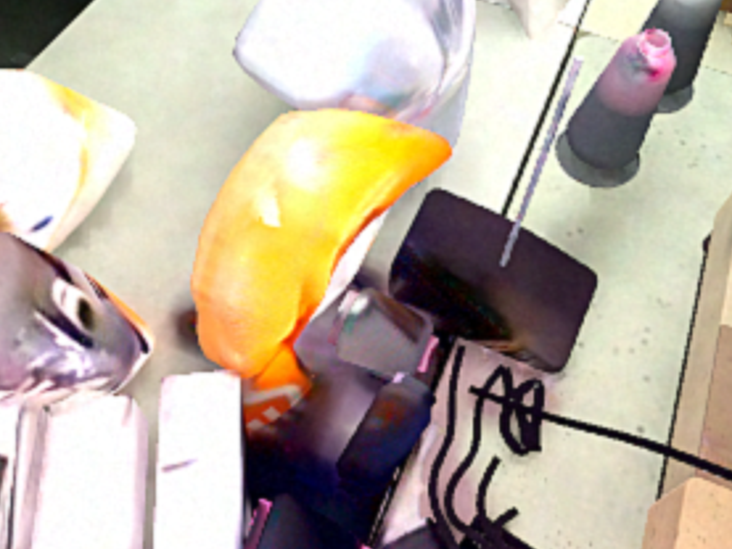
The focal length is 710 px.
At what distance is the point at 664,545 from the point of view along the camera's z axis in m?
0.588

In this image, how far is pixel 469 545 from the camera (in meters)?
0.675

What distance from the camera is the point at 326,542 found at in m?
0.614

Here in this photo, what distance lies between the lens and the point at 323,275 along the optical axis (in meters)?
0.627

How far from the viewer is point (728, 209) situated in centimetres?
79.8

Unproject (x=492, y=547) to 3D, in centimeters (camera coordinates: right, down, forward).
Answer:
(12.0, 25.5, 66.5)

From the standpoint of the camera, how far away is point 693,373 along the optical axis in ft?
2.313

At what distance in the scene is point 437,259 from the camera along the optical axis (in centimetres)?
75.9

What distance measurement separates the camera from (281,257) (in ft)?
2.026

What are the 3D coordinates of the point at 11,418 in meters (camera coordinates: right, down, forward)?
(-0.296, 0.121, 0.606)

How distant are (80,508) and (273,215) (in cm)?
29.9
